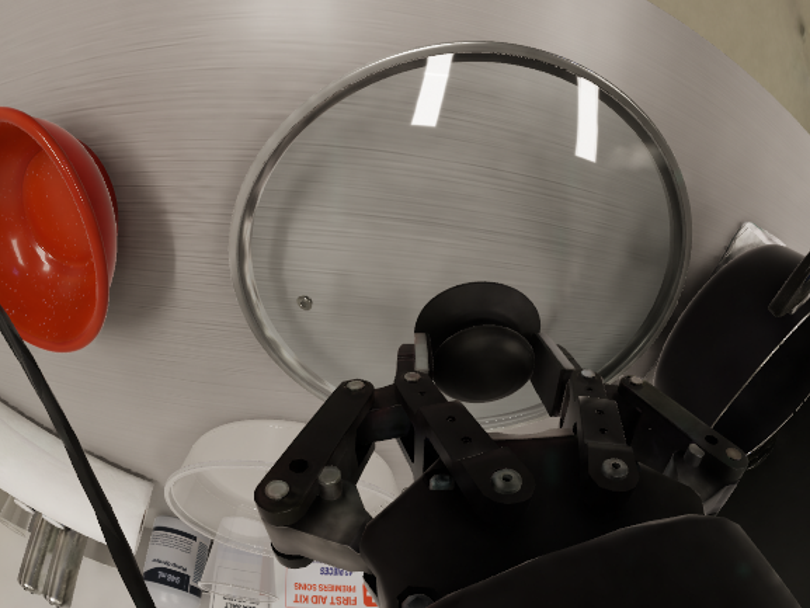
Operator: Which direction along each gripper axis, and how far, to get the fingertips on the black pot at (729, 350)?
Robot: It's 20.8 cm to the right, 2.6 cm down and 3.1 cm forward in the gripper's frame.
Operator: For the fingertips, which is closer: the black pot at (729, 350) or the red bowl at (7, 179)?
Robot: It would be the black pot.
